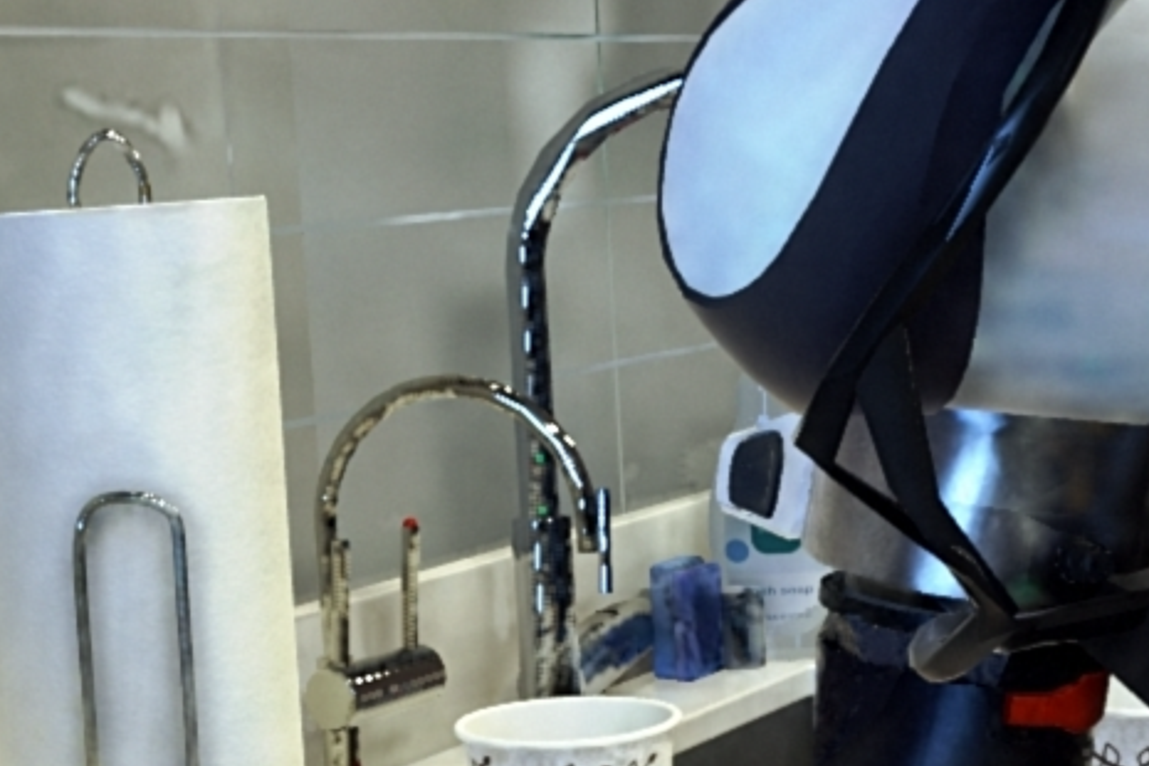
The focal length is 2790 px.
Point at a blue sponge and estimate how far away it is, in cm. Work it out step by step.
Pixel: (688, 646)
Opposite edges: (684, 556), (688, 681)
Size in the image = sqrt((688 - 684)^2 + (681 - 556)^2) = 125 px
True size: about 8.1 cm
Depth = focal length * true size / size in the image = 2790 * 8.1 / 125 = 180.8 cm
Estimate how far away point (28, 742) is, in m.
1.19
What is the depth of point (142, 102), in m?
1.40
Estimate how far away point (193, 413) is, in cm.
115.7
